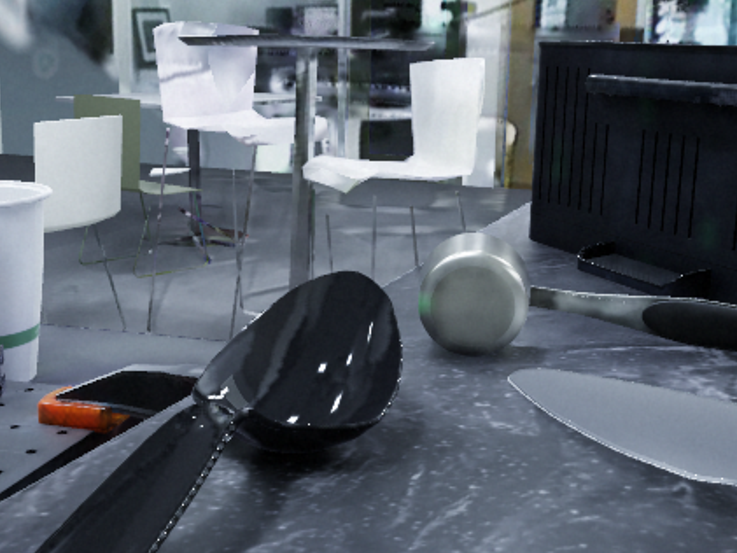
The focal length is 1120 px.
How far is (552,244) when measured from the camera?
0.61 m

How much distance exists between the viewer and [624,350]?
1.368 feet

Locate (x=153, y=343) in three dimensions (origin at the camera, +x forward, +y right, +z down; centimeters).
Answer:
(72.9, -14.0, 4.4)

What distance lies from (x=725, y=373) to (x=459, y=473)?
0.454 ft

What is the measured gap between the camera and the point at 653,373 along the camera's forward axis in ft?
1.28

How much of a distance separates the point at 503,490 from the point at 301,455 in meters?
0.06

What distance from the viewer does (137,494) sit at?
0.24 m

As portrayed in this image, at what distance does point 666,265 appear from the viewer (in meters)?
0.53

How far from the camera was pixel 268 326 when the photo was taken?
1.134 ft

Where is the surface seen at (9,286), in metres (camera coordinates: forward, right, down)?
(0.617, -0.197, 0.005)

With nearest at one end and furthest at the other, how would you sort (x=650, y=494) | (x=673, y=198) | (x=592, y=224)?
(x=650, y=494) → (x=673, y=198) → (x=592, y=224)

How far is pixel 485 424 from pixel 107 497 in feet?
0.45

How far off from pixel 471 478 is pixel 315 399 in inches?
2.34

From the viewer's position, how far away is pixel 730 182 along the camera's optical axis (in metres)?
0.48

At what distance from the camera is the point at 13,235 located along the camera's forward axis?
2.003ft

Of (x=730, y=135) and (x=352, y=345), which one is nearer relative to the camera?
(x=352, y=345)

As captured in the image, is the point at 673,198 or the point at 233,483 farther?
the point at 673,198

